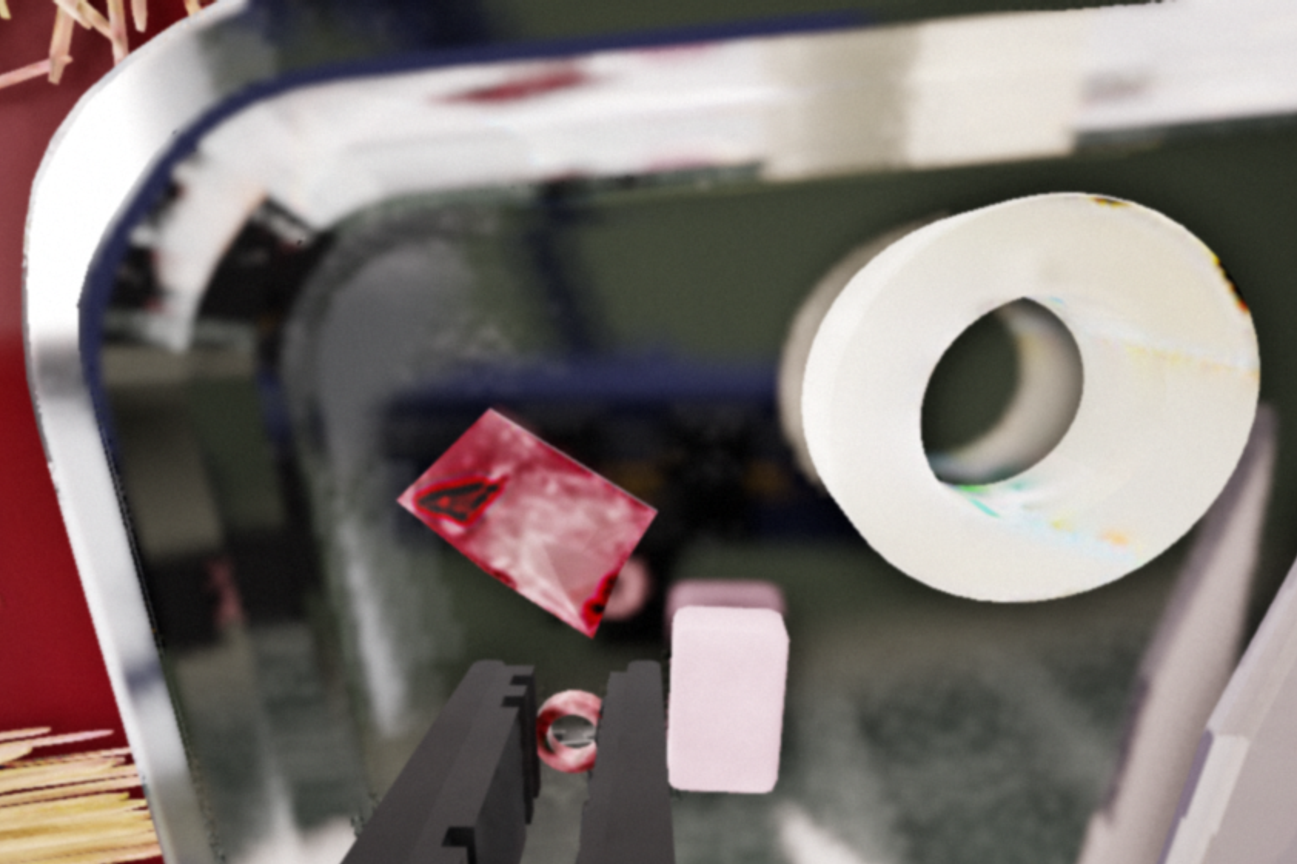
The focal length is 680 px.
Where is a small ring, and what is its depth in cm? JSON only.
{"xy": [576, 701], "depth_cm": 7.8}
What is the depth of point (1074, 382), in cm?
9.3
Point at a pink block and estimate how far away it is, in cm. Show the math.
Position in the image: (743, 709)
Edges: (723, 791), (731, 608)
Apparent span = √((731 − 723)² + (791 − 608)²) = 183 px
Actual span ≈ 2.6 cm
Distance from the camera = focal length × actual span ÷ apparent span = 680 × 2.6 ÷ 183 = 9.7 cm
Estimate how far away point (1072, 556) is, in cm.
8.1
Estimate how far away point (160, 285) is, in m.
0.080
